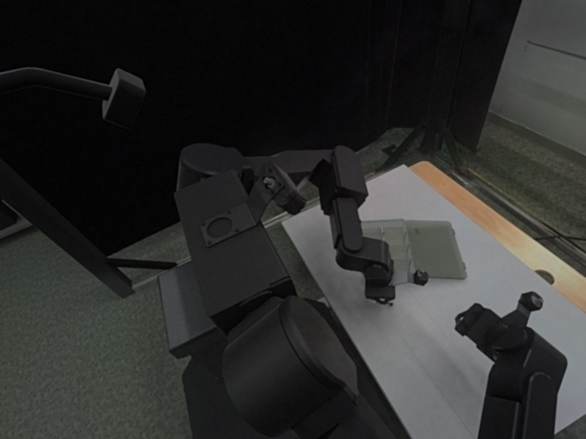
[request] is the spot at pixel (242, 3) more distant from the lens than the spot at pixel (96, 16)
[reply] Yes
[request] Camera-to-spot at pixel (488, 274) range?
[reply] 84.9 cm
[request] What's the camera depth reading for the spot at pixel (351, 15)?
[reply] 145.5 cm
